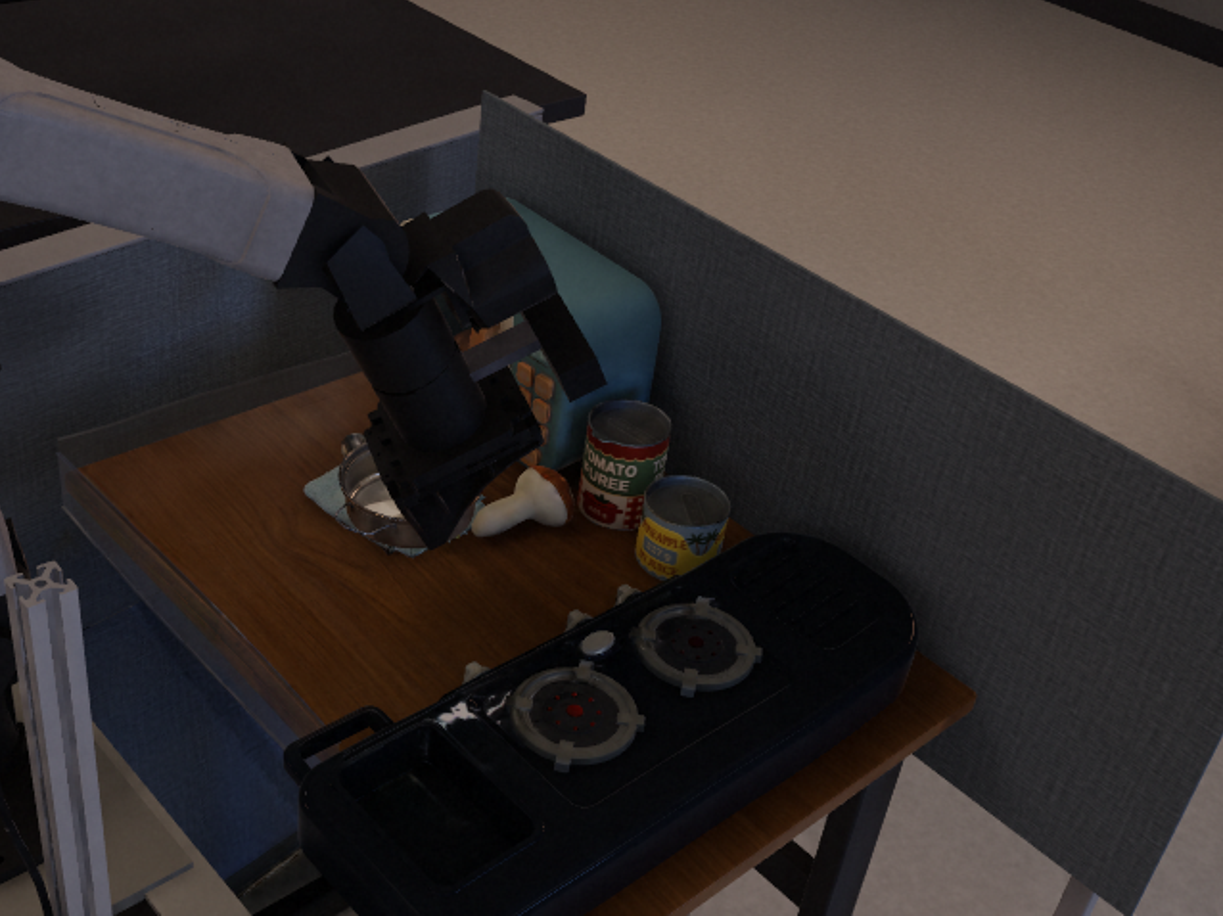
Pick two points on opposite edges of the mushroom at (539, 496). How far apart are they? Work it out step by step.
Actual span ≈ 6.5 cm
Endpoints: (486, 504), (570, 492)
Apparent span = sqrt((570 - 486)^2 + (504 - 492)^2) = 85 px
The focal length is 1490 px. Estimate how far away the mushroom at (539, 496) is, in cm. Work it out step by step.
Depth = focal length * actual span / apparent span = 1490 * 6.5 / 85 = 113.9 cm
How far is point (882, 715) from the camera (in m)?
1.040
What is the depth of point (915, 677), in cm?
107.7
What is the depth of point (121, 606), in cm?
131.9
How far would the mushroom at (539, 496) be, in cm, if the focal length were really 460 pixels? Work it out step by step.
Depth = focal length * actual span / apparent span = 460 * 6.5 / 85 = 35.2 cm
